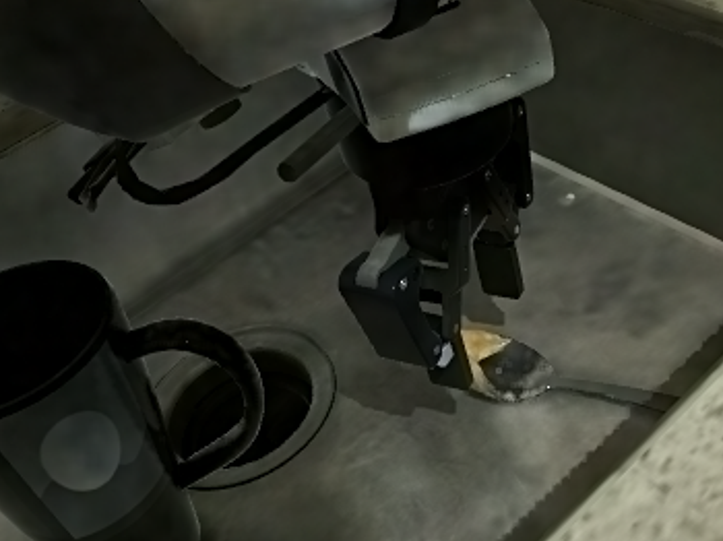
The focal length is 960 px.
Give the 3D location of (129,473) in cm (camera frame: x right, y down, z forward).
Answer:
(-9.7, 8.7, 42.4)

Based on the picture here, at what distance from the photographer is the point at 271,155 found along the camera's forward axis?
0.655 metres

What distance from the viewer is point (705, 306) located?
51.7cm

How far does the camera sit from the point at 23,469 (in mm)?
394

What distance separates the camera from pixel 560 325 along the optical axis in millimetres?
539

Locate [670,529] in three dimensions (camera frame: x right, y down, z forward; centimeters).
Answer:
(9.0, 7.5, 26.7)

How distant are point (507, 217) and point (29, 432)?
221 mm

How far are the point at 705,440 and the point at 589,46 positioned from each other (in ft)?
1.031

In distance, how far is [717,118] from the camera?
0.489 m

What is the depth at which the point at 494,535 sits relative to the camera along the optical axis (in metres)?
0.454

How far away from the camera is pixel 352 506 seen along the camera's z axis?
0.492 m

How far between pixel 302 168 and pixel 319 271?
0.297 meters

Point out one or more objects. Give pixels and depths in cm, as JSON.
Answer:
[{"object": "black mug", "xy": [50, 399], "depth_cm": 37.8}, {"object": "spoon", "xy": [533, 374], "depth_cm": 51.5}]

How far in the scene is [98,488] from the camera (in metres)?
0.415
